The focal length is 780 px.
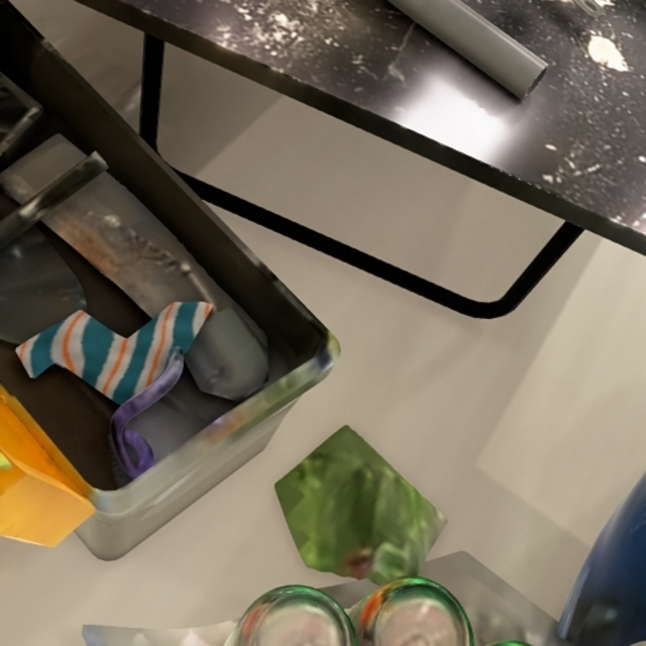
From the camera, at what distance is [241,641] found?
15.85 inches

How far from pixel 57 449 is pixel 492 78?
1.196 ft

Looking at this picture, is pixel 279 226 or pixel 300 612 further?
pixel 279 226

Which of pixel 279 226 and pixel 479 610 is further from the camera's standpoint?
pixel 279 226

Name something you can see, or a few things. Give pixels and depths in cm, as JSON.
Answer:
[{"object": "long gray pipe", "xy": [469, 27], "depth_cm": 51.0}]

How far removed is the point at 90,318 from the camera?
496 millimetres

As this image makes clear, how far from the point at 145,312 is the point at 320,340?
0.378ft

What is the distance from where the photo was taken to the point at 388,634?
41.3 cm

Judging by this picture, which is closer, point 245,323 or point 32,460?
point 32,460

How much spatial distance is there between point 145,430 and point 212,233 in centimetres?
13.5

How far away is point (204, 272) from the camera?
53.0 cm

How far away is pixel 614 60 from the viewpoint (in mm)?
572

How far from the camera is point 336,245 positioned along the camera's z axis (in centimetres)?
71.0

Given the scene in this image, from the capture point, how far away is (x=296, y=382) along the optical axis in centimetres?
46.2

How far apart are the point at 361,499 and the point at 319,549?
50 mm

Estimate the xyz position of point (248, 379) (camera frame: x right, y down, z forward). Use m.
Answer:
(-0.048, 0.036, 0.505)

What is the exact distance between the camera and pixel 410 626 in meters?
0.418

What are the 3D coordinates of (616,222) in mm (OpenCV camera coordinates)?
(183, -63, 488)
